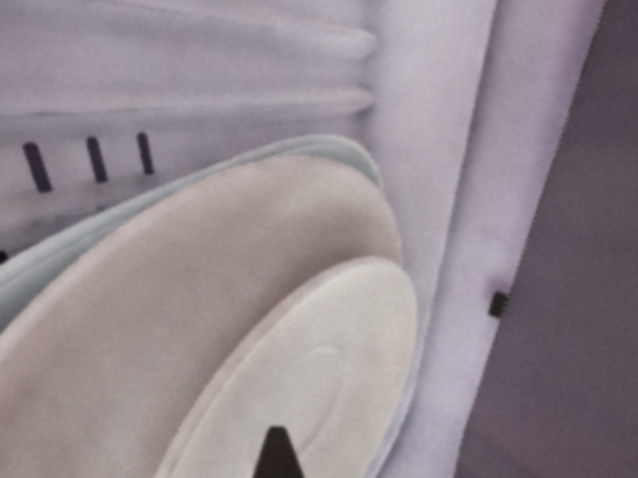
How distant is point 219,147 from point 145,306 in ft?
0.199

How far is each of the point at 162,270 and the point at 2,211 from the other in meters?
0.041

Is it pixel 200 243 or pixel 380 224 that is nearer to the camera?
pixel 200 243

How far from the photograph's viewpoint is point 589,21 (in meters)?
0.114

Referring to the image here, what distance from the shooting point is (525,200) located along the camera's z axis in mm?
144

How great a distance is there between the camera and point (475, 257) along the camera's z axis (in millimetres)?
166

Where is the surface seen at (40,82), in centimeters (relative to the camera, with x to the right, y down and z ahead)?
(-6.7, -3.8, 5.6)

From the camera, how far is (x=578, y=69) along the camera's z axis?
120mm

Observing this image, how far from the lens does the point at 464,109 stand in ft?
0.448

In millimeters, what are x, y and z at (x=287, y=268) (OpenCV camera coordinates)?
(-15, 10, 111)

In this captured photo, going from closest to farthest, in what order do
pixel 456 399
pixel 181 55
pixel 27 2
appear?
1. pixel 27 2
2. pixel 181 55
3. pixel 456 399

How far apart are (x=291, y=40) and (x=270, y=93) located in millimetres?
22

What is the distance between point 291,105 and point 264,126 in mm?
14

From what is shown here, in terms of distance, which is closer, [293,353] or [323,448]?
[293,353]

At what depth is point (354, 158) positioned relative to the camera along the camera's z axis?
0.114 m

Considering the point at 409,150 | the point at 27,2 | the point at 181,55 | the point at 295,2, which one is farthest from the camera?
the point at 409,150

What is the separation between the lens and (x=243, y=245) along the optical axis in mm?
87

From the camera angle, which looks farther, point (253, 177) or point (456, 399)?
point (456, 399)

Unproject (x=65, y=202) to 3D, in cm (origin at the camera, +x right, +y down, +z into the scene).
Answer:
(-6.9, -1.0, 6.6)

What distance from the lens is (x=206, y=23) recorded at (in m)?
0.080

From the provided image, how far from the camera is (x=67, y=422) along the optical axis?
0.061 m

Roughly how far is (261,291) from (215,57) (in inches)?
3.21

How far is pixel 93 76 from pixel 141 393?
87 mm
